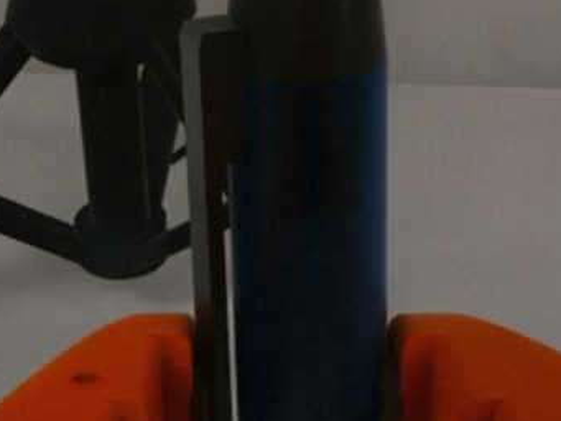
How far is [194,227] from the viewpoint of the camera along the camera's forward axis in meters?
0.088

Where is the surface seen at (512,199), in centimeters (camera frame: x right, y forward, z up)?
(6.7, 39.2, 0.3)

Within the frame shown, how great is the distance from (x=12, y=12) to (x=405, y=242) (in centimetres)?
13.7

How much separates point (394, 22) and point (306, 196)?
0.363 metres

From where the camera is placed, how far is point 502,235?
1.237 feet

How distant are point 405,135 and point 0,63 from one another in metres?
0.169

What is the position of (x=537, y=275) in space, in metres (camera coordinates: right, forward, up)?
(0.068, 0.361, -0.017)

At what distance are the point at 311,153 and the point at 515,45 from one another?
1.212 ft

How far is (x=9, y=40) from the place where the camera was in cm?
28.5

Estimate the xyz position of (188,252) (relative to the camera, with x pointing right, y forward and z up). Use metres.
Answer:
(-0.025, 0.372, -0.011)

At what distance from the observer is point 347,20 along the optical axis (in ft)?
0.265

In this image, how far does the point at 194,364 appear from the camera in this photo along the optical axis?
0.297 ft

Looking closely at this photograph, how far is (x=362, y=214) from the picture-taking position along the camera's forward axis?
8.6cm

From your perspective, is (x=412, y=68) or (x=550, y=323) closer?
(x=550, y=323)

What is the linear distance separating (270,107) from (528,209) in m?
0.314

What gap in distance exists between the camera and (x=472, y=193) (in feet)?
1.298

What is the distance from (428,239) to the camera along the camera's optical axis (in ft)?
1.234

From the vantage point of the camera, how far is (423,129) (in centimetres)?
42.7

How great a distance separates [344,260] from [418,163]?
0.326 metres
